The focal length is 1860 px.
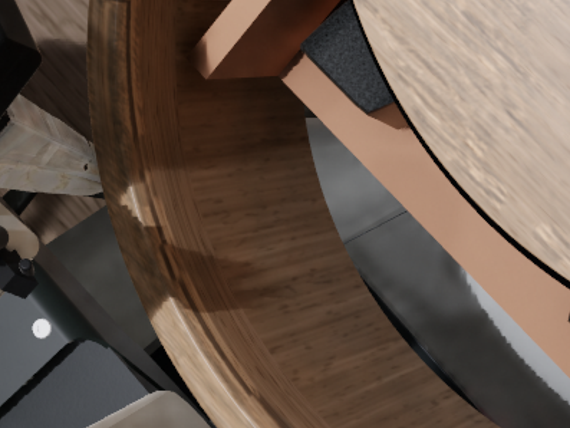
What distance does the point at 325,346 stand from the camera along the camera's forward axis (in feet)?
2.432

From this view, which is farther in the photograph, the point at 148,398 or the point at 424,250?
the point at 424,250

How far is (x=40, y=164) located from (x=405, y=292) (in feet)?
1.140

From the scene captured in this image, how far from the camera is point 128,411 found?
0.757 metres

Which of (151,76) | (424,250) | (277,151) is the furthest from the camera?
(424,250)

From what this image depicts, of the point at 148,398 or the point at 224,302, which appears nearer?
the point at 224,302

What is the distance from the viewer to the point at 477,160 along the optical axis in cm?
62.9

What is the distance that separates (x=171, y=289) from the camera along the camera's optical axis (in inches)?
26.66

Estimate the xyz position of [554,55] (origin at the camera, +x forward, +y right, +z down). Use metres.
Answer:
(0.614, 0.089, -0.052)

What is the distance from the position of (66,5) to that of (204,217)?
2.185 ft

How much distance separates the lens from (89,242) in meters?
1.078

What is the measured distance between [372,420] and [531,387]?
248mm

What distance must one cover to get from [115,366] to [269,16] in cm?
21.2

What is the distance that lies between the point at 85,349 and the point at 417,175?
0.195 metres

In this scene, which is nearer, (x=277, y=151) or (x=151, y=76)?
(x=151, y=76)

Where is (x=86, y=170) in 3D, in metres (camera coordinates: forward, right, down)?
(0.686, -0.073, -0.016)

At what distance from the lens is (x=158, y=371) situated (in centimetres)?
88.5

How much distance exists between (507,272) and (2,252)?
242 millimetres

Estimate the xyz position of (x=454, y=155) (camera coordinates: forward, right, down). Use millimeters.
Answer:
(632, 58, -20)

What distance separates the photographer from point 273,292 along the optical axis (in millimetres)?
735

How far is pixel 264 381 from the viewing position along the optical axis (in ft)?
2.253

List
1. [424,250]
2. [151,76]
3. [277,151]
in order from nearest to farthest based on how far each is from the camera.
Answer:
[151,76] → [277,151] → [424,250]

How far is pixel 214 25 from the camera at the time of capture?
708 millimetres
